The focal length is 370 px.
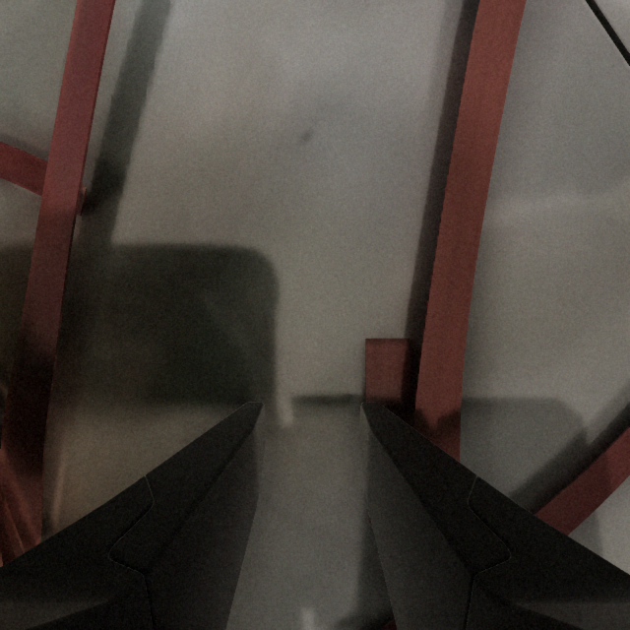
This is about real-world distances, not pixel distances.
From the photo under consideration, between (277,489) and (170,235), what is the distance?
0.074 metres

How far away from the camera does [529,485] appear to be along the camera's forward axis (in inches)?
3.81

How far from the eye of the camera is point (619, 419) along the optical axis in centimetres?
9.8

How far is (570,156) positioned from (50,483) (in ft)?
0.545

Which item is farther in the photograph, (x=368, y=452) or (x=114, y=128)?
(x=114, y=128)

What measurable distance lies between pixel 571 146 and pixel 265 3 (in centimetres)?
9.6

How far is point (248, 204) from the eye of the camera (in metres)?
0.102

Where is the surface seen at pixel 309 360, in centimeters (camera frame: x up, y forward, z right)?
(-1.2, 9.9, -0.1)

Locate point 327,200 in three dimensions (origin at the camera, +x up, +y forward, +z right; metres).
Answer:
(0.032, 0.102, 0.003)

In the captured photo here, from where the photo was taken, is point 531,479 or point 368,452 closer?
point 368,452

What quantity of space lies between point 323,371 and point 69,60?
8.7 centimetres

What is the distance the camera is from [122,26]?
0.105m

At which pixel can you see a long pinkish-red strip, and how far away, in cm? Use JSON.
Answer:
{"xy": [496, 46], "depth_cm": 9.6}

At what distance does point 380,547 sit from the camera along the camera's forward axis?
2.67 inches

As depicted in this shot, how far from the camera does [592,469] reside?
92 millimetres

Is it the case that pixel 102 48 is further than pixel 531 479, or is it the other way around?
pixel 531 479

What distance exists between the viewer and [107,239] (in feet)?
0.331

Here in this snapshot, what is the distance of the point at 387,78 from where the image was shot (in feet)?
0.344
